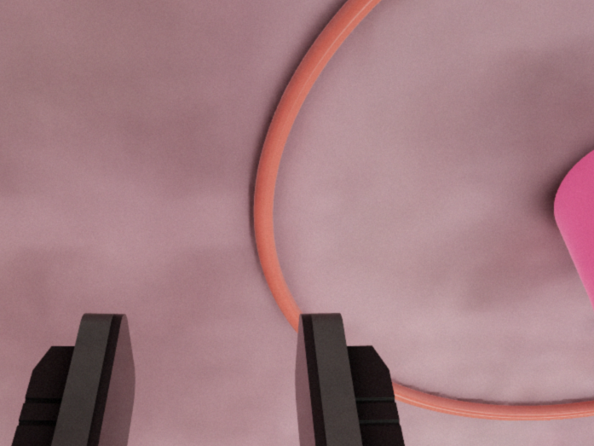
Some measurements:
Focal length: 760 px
* **the orange ring at x=320, y=49 z-depth (cm):** 13.2
* **distant one of the point at x=583, y=269, the point at x=406, y=396:** point at x=406, y=396
* **closest to lens, the point at x=115, y=329 or the point at x=566, y=194:** point at x=115, y=329
* **spatial distance the point at x=96, y=345 to the orange ring at x=320, y=49 (cm):** 6.2
